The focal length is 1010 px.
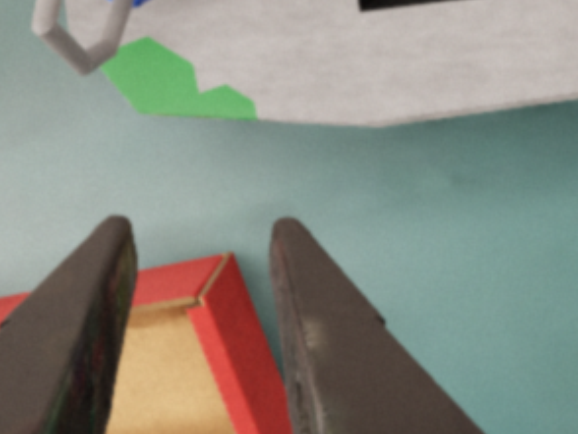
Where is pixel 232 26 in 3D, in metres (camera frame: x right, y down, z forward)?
(-0.013, -0.043, 0.224)

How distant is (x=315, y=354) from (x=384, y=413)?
0.55 inches

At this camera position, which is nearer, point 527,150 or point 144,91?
point 144,91

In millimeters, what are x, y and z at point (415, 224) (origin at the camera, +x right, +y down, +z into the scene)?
(41, 2, 332)

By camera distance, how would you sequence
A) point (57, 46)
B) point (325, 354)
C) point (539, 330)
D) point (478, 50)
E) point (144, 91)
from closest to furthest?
point (325, 354) < point (57, 46) < point (478, 50) < point (144, 91) < point (539, 330)

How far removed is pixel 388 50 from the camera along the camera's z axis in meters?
0.218

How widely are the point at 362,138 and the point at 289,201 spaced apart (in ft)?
0.114

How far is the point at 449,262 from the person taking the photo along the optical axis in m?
0.335

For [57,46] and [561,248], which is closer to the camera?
[57,46]

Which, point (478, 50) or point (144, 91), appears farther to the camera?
point (144, 91)

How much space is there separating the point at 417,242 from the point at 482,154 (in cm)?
3.8

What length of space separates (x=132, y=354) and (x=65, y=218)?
5.8 cm

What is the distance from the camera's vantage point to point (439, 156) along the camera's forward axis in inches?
12.59

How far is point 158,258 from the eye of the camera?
0.364 m

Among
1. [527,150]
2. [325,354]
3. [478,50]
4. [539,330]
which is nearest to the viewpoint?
[325,354]

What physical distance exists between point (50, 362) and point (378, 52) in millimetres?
117

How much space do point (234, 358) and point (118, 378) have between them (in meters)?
0.072

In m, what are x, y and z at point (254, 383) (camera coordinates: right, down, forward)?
(-0.012, 0.057, 0.348)

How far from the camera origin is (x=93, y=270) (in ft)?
0.480

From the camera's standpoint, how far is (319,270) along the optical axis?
0.149 metres

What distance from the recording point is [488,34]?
0.691ft

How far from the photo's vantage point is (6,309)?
37.5 centimetres

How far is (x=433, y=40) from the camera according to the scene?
0.214 meters
